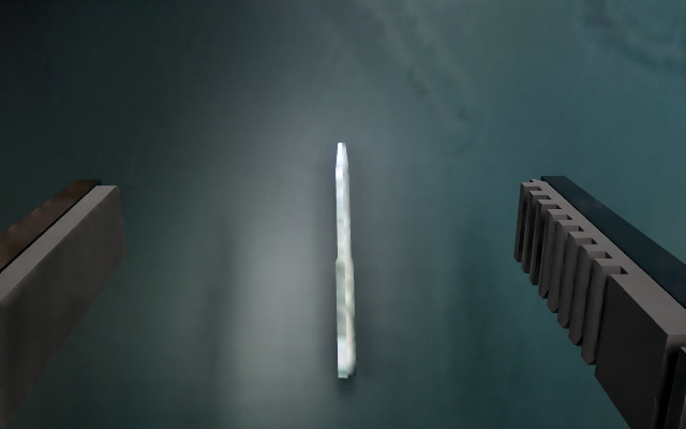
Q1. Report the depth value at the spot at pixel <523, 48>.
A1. 7.9 in.

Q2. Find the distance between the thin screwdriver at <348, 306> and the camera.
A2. 7.2 in.

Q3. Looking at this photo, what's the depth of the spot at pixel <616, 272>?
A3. 2.7 in.

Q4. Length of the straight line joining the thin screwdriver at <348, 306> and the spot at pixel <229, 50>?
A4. 3.4 in.

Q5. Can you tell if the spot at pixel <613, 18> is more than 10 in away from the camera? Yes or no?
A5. No.

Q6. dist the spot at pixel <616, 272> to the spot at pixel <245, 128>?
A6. 5.7 in.

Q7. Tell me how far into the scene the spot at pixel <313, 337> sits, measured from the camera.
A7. 7.4 in.

